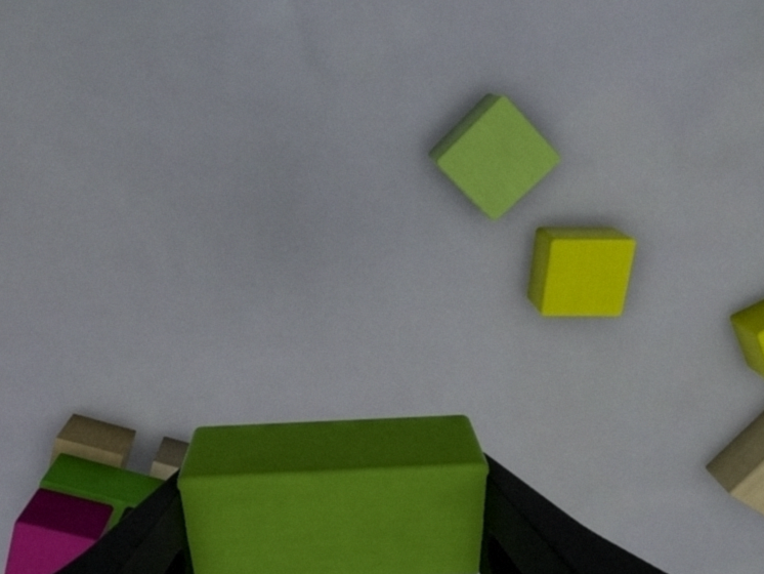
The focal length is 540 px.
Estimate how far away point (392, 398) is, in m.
0.212
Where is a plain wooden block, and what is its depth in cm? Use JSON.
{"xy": [757, 472], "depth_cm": 20.7}
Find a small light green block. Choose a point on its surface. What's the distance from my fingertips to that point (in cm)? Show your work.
Where the fingertips would meet: at (334, 483), depth ≈ 11.0 cm
Small light green block: at (485, 166), depth ≈ 16.6 cm
Ahead = object depth - fingertip depth = 16.6 - 11.0 = 5.6 cm
Right of the fingertips ≈ 4.6 cm
Down from the fingertips ≈ -7.4 cm
Total distance = sqrt(ahead^2 + right^2 + down^2) = sqrt(5.6^2 + 4.6^2 + (-7.4)^2) = 10.4 cm
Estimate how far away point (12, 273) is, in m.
0.192
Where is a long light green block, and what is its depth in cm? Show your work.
Location: (404, 520)
Edges: (183, 508), (485, 493)
Apparent size = sqrt((485 - 183)^2 + (508 - 493)^2) = 302 px
Actual size ≈ 5.4 cm
Distance from the camera = focal length * actual size / apparent size = 540 * 5.4 / 302 = 9.7 cm
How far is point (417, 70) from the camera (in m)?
0.172
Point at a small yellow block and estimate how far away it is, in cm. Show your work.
Location: (599, 284)
Edges: (581, 226), (581, 315)
Apparent size = 315 - 226 = 89 px
Actual size ≈ 3.0 cm
Distance from the camera = focal length * actual size / apparent size = 540 * 3.0 / 89 = 18.2 cm
